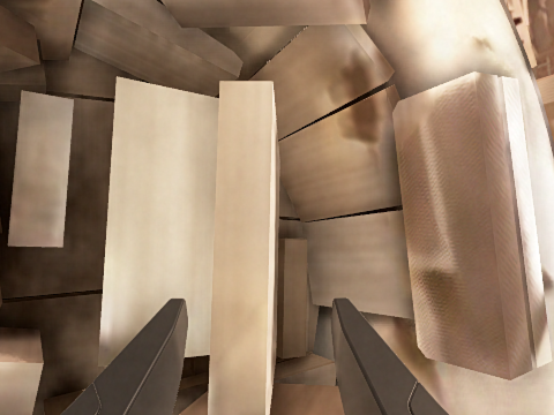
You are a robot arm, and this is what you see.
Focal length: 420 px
Operator: Tell me how far it is between the wooden block at pixel (253, 151) and point (144, 306). Report lengths in centimetres. Roughly is fine.
Robot: Approx. 7 cm
Operator: Which one is farther, camera-wise: the wooden block at pixel (253, 151) or point (144, 306)?
Robot: Point (144, 306)
Operator: I need to know which of point (380, 181) and point (224, 2) is farther from the camera.
Robot: Point (380, 181)
